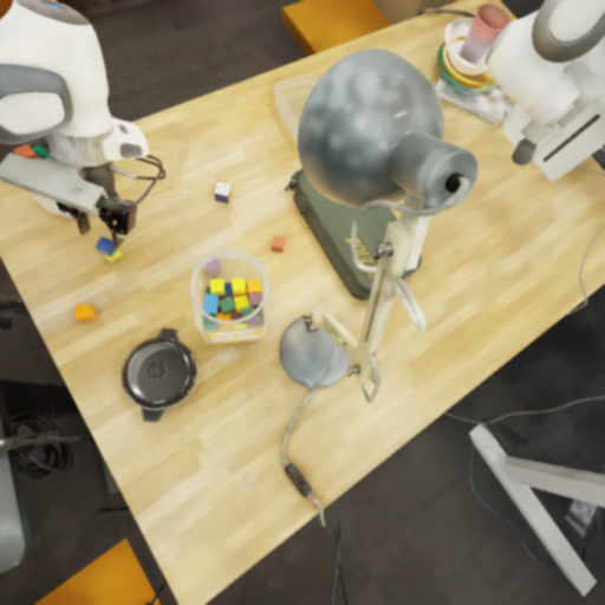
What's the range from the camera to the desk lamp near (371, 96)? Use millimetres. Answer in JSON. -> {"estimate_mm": 319}
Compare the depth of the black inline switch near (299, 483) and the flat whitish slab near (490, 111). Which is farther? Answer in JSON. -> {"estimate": "flat whitish slab"}
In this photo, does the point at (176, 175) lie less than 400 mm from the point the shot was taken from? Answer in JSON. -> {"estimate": false}
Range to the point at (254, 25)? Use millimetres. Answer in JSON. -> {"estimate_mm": 1946}
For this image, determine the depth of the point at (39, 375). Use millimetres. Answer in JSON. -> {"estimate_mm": 1315}
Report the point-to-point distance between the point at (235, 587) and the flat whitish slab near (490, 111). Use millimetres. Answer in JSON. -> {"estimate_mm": 1667}
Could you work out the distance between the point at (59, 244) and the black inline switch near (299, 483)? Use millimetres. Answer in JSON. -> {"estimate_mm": 655}
